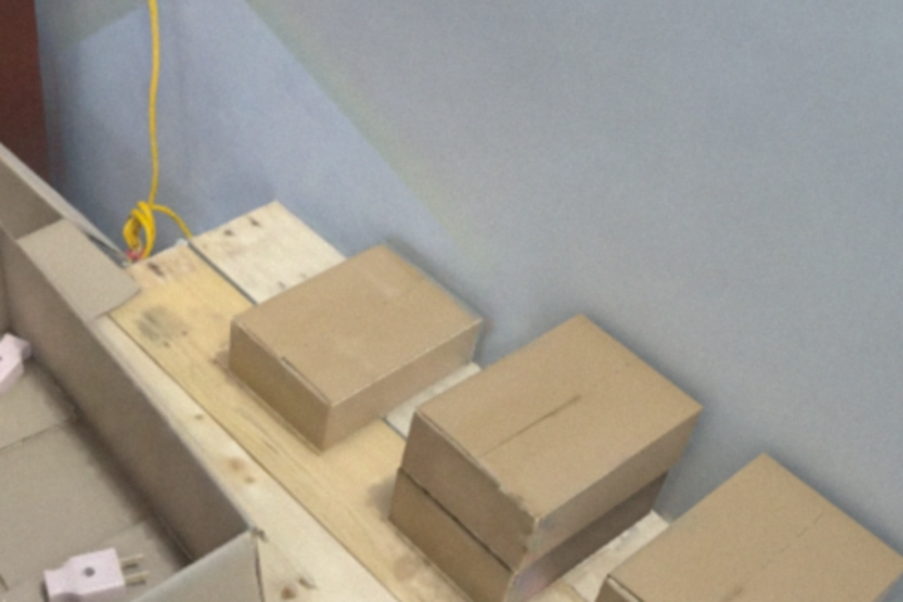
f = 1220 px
I need the width of the closed cardboard box at 362,368. I need it in m. Just the number. Answer: 0.153
How far is the closed cardboard box at 362,368 from the yellow cable at 130,235? I need it in m. Just the number. Answer: 0.341
Pick the nearer of the yellow cable at 130,235 and the closed cardboard box at 362,368. Answer: closed cardboard box
